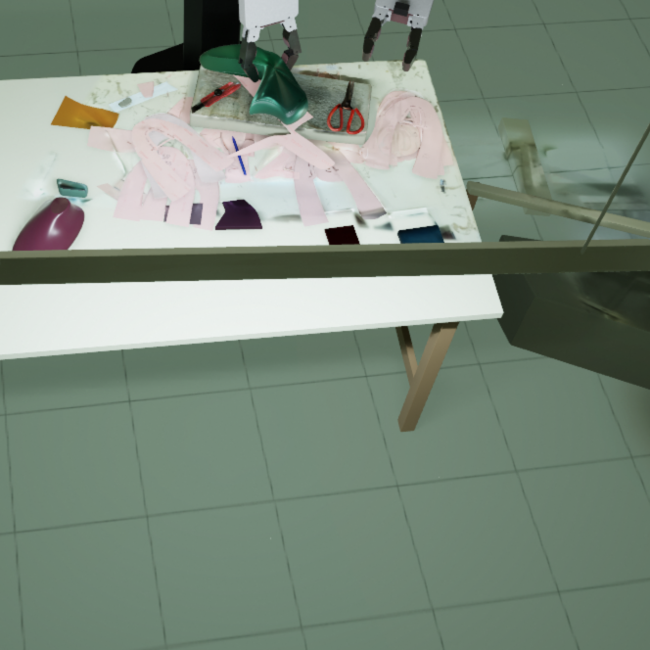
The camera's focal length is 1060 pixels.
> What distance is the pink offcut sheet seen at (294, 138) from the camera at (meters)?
2.86
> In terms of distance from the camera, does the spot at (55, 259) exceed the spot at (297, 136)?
No.
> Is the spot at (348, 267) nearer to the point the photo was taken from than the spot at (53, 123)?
Yes.
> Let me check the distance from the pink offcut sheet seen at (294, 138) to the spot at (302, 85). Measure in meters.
0.20
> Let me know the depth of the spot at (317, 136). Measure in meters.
2.92
